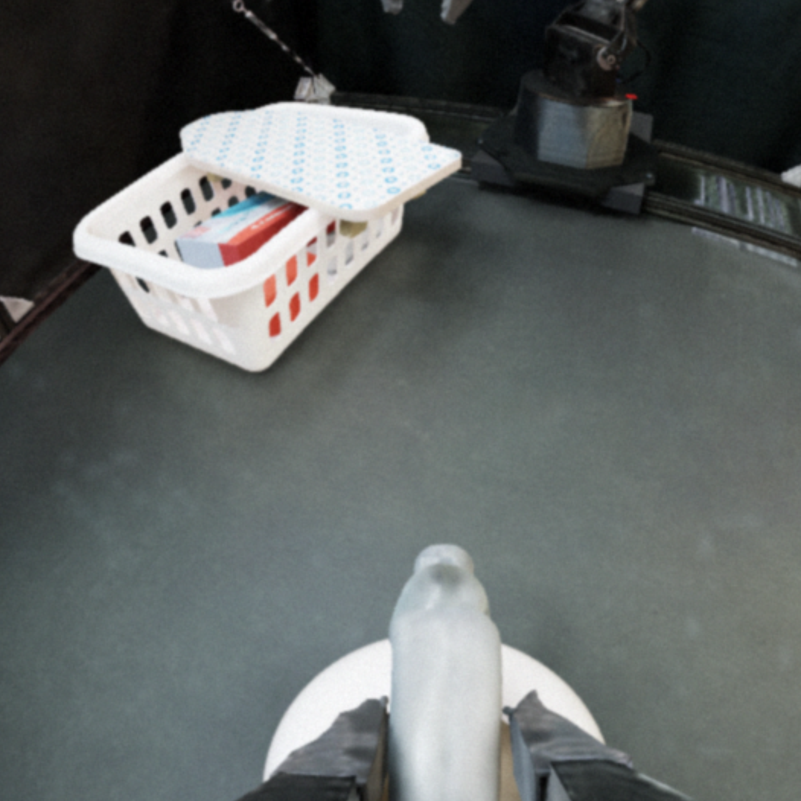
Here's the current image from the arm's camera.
the white plastic basket located at (217, 294) offset from gripper (L/R) ... 5.0 inches left
camera-to-white plastic basket located at (217, 294) distance ... 12.5 inches
